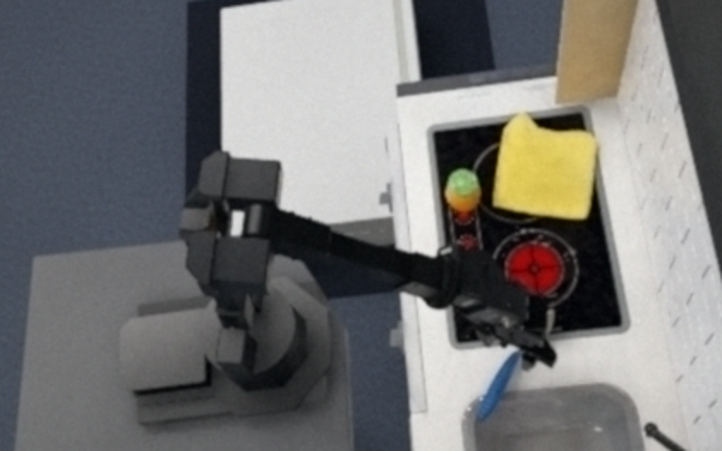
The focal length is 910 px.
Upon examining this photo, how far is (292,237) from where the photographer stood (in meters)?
0.688

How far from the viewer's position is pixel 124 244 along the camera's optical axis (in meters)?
2.033

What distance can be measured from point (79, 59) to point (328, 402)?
1532 millimetres

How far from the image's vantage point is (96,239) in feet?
6.719

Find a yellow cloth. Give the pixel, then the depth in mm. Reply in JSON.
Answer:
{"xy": [556, 170], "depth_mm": 1085}

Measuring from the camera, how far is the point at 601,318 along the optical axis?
101.5cm

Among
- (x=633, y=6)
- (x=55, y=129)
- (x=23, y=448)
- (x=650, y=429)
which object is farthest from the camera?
(x=55, y=129)

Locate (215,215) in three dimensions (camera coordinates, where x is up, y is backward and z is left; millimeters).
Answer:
(8, -706, 113)

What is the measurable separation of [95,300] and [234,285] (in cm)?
48.2

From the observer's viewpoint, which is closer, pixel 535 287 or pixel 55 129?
pixel 535 287

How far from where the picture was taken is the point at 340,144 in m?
1.885

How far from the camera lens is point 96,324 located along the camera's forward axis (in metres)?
1.081

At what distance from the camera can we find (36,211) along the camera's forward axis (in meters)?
2.098

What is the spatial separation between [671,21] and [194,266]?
47.5 centimetres

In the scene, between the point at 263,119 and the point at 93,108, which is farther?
the point at 93,108

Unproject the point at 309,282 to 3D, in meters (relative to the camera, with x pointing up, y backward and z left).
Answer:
(-0.065, -1.042, 0.059)

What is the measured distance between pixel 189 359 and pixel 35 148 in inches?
53.26

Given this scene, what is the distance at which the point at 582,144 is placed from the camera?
109.2 cm
